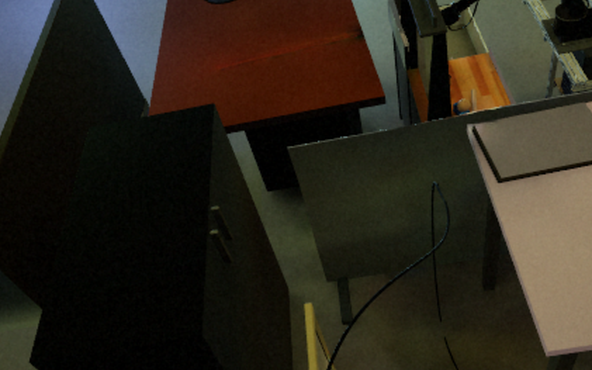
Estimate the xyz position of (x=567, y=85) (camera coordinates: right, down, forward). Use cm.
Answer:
(109.0, -39.7, 232.9)

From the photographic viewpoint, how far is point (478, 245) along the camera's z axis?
6.814 feet

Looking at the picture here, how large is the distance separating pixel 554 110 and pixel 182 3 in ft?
4.913

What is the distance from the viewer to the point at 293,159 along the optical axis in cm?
174.9

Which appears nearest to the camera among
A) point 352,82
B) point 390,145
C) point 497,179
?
point 497,179

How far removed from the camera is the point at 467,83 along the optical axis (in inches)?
78.30

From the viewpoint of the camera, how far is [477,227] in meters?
1.999

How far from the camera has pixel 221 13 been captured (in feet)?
7.461

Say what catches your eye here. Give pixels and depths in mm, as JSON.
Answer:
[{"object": "laptop", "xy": [560, 131], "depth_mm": 1518}]

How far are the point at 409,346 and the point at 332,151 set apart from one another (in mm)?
750

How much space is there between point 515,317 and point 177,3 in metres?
1.749

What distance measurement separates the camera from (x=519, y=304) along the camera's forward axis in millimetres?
1976

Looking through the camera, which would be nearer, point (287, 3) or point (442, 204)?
point (442, 204)

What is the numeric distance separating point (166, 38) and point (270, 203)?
78.7 cm

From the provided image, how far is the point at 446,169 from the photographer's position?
1.827m

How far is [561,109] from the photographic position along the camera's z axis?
157.2 centimetres

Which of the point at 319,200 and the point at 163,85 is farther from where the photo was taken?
the point at 163,85

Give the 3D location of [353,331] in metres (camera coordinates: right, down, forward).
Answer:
(0.208, 0.524, 2.040)
